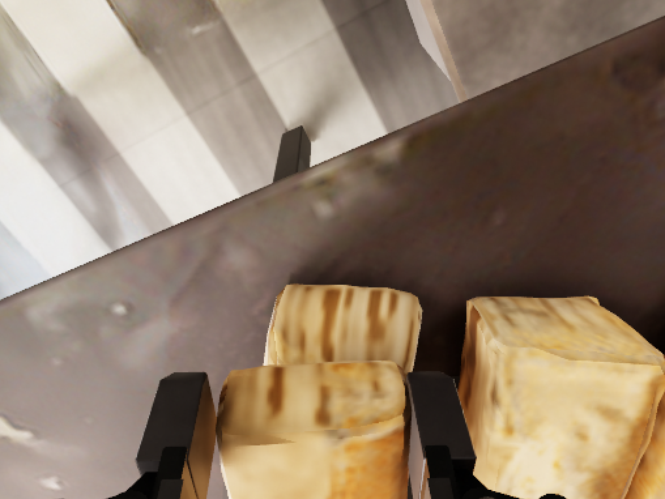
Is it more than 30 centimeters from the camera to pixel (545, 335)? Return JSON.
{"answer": false}
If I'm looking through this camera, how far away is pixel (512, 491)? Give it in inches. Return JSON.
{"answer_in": 5.5}
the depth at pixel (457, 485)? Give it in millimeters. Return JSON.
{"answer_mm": 90}
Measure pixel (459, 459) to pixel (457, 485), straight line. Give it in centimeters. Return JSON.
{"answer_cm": 0.4}
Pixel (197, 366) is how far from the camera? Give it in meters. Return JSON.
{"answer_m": 0.152}
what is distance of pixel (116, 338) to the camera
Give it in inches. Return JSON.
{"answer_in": 5.8}
